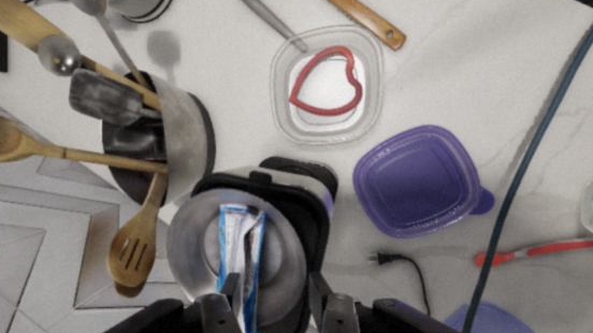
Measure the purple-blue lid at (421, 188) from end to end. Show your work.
Physical size ≈ 17.2 cm
Endpoints: (394, 134), (441, 228)
Size in the image = √((441 - 394)² + (228 - 134)²) = 105 px
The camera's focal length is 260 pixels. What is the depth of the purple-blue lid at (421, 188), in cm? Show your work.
Distance = focal length · physical size / size in the image = 260 · 17.2 / 105 = 42.6 cm
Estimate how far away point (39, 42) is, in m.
0.325
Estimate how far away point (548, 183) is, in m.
0.379
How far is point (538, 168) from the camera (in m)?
0.378
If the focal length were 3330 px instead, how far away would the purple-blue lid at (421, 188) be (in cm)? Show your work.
Distance = focal length · physical size / size in the image = 3330 · 17.2 / 105 = 545.5 cm
